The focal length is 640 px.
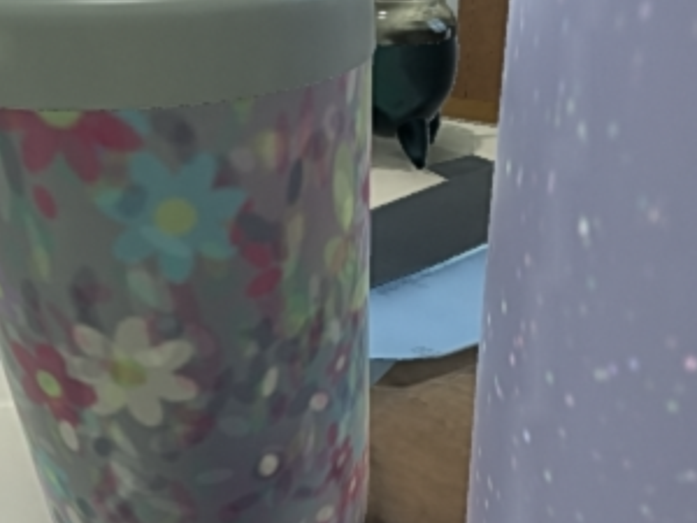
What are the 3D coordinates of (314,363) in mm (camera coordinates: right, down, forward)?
(-8, 23, 143)

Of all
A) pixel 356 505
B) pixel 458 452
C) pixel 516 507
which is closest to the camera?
pixel 516 507

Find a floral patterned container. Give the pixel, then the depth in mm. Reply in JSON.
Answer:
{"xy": [191, 233], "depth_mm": 113}

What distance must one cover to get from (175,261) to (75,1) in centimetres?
4.5

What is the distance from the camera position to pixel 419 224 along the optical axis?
36.9 centimetres

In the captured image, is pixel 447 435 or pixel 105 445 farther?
pixel 447 435

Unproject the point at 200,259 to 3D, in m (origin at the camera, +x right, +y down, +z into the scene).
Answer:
(-0.027, -0.001, 0.116)

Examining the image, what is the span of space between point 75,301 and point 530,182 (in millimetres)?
83

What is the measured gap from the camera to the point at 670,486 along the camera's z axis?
0.301 feet

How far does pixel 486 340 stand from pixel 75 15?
9.1 centimetres

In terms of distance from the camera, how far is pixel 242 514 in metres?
0.150

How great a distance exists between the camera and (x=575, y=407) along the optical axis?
0.325 ft

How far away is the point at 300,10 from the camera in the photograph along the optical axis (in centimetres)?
10.5

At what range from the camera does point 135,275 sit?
115mm

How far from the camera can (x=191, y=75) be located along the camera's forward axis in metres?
0.099

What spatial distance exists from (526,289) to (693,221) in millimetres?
32

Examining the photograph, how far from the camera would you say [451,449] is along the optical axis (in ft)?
0.744
